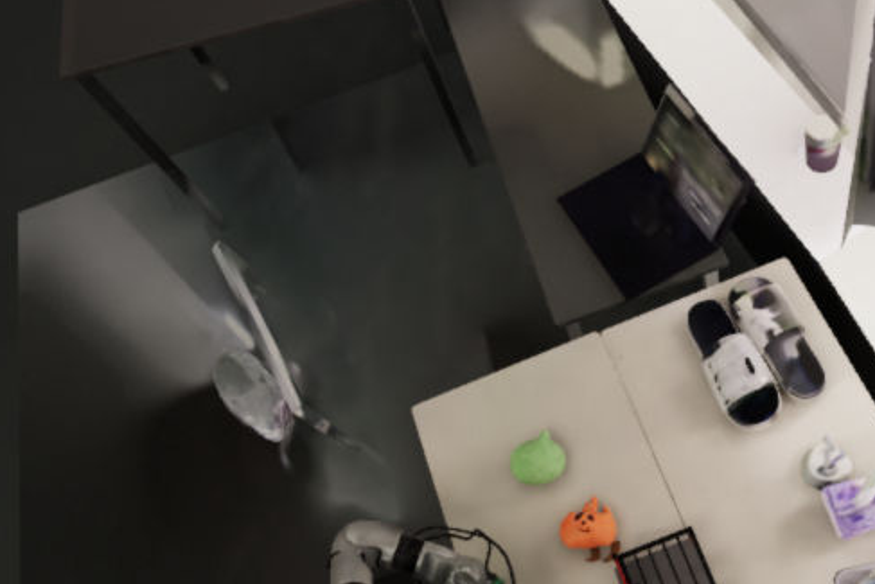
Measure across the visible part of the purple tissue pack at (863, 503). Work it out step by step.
Physical span ≈ 8.4 cm
Edges: (855, 480), (873, 529)
Span in the image = sqrt((873 - 855)^2 + (529 - 480)^2) = 52 px
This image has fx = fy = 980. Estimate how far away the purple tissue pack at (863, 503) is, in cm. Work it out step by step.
Distance from the camera = focal length * physical span / span in the image = 980 * 8.4 / 52 = 158.3 cm
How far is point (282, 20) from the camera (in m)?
2.493
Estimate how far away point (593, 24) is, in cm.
254.1
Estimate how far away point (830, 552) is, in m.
1.650
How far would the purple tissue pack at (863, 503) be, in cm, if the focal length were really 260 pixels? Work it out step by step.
Distance from the camera = focal length * physical span / span in the image = 260 * 8.4 / 52 = 42.0 cm
